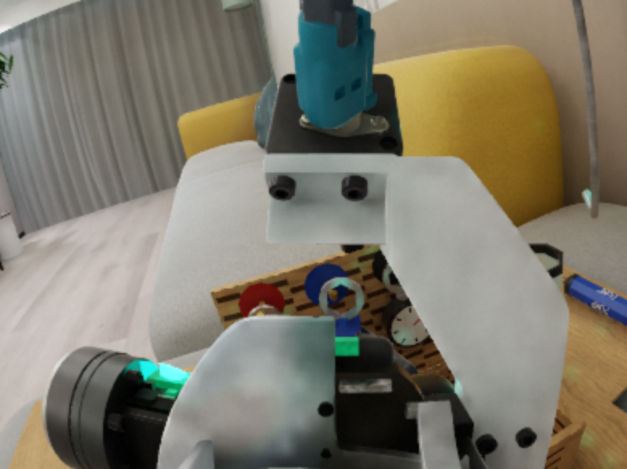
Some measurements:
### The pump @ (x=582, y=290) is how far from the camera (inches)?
about 12.7 in

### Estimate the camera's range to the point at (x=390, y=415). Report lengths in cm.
about 8.0 cm

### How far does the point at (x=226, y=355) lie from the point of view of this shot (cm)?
about 8.0 cm

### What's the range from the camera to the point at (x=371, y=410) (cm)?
about 8.0 cm

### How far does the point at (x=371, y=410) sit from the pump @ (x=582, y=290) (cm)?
about 35.2 cm

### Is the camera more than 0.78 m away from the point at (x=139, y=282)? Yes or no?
yes

